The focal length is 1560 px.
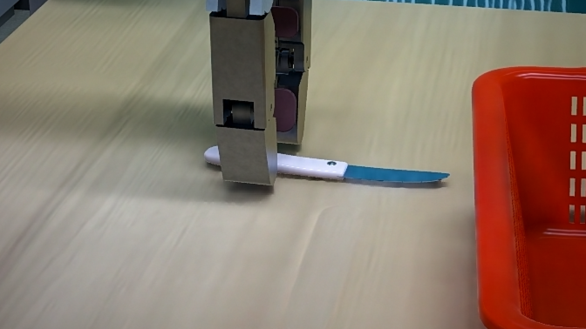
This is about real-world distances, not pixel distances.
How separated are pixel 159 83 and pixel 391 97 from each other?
7.32 inches

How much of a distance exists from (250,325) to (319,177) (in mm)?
208

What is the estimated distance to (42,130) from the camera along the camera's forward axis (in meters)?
1.151

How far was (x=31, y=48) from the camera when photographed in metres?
1.323

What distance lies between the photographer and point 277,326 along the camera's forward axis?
0.880m

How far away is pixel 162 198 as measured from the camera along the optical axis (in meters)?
1.040

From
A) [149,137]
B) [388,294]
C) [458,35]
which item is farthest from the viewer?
[458,35]

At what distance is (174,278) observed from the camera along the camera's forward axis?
93.5 cm

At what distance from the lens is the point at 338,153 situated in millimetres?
1113

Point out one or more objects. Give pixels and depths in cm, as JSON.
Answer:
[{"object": "pale handled knife", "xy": [316, 164], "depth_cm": 107.1}, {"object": "red plastic basket", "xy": [521, 127], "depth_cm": 96.7}]

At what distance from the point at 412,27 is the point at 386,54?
7.8cm

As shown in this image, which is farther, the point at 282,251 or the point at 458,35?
the point at 458,35

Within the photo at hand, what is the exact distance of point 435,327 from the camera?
880mm

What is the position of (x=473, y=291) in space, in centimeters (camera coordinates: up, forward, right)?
(-7.5, 92.0, 10.6)

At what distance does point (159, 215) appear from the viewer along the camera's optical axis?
1.016m

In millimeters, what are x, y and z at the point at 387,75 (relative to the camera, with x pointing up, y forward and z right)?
(73, 1265, 77)

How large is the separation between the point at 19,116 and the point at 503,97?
404 millimetres

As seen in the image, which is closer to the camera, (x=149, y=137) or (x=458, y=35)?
(x=149, y=137)
